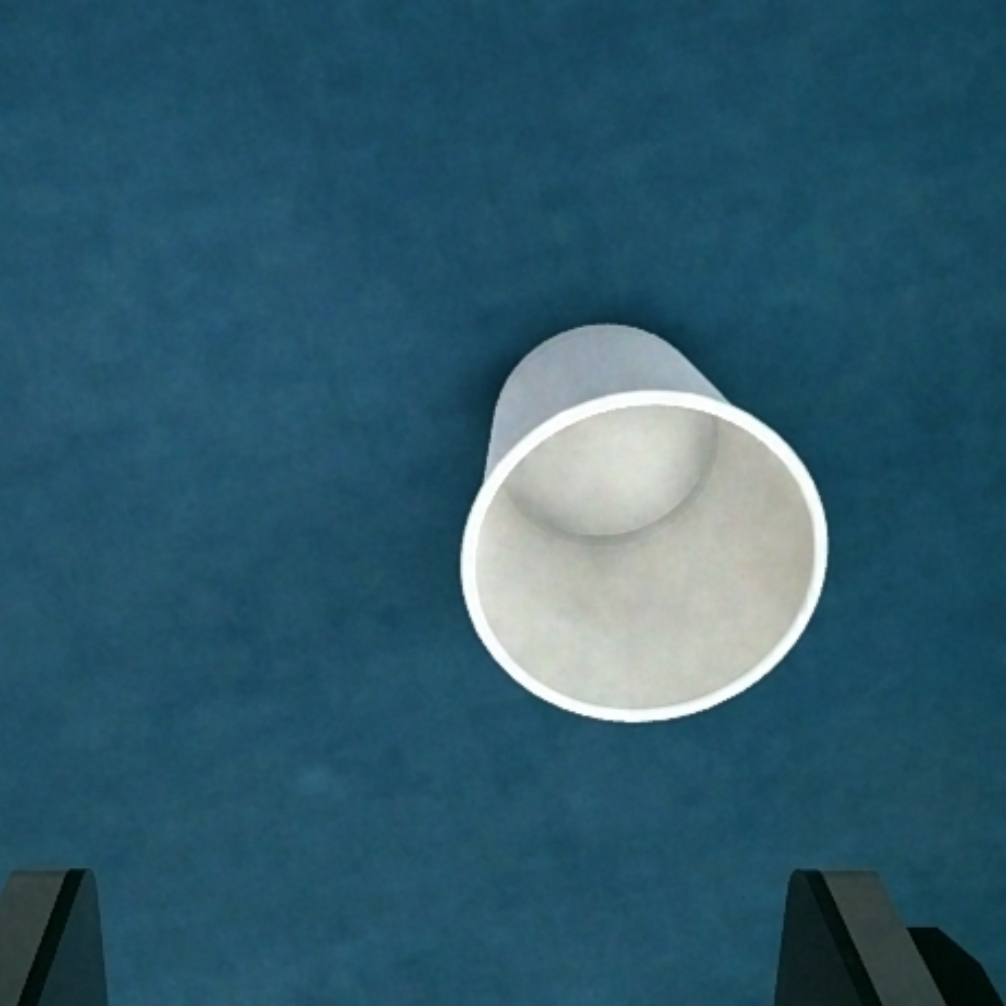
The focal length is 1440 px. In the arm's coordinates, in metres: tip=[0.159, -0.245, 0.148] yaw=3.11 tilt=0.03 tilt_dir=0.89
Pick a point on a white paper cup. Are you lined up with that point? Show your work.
White paper cup: pixel (616, 546)
Going straight down, the gripper lands at: (435, 298)
Gap right in the image ≈ 0.047 m
Gap up in the image ≈ -0.061 m
Image right, in the arm's axes = (cos(yaw), sin(yaw)) = (cos(3.11), sin(3.11)) = (-1.000, 0.032)
Image up, in the arm's axes = (-sin(yaw), cos(yaw)) = (-0.032, -1.000)
Move = gap right × image right + gap up × image up = 0.047 × (-1.000, 0.032) + (-0.061) × (-0.032, -1.000) = (-0.045, 0.063) m
Goal = tip + move = (0.159, -0.245) + (-0.045, 0.063) = (0.114, -0.182) m
Length of the move = √((-0.045)² + 0.063²) = 0.077 m
Lined up (within 0.02 m)? 0.077 ≥ 0.02, so no
